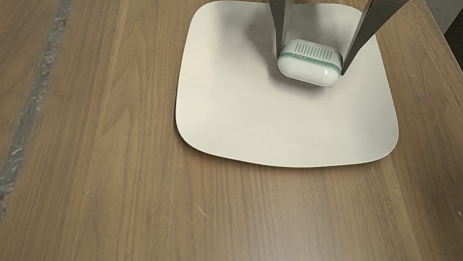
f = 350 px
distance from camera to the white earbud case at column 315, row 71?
33 cm
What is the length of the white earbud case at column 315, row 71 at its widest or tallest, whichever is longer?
6 cm
